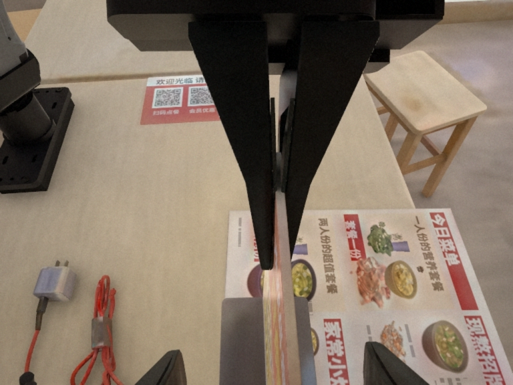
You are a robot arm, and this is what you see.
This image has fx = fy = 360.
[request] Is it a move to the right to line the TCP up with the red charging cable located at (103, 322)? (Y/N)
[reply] N
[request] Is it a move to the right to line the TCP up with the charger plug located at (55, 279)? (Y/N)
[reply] N
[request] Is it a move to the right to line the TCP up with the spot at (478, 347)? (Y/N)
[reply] Y
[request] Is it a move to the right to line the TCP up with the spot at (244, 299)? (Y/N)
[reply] N
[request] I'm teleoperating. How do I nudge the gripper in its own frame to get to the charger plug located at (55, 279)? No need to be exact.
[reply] left by 23 centimetres, down by 16 centimetres, forward by 27 centimetres
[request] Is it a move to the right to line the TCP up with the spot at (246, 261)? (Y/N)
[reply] N
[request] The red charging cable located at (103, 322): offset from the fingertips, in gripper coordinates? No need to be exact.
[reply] left by 17 centimetres, down by 19 centimetres, forward by 24 centimetres
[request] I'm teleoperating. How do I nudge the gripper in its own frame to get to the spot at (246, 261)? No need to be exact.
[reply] left by 2 centimetres, down by 16 centimetres, forward by 31 centimetres
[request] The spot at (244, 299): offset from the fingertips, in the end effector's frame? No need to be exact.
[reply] left by 1 centimetre, down by 8 centimetres, forward by 13 centimetres
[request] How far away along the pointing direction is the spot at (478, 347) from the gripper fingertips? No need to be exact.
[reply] approximately 23 centimetres
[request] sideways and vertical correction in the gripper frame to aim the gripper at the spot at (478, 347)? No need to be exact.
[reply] right by 23 centimetres, down by 21 centimetres
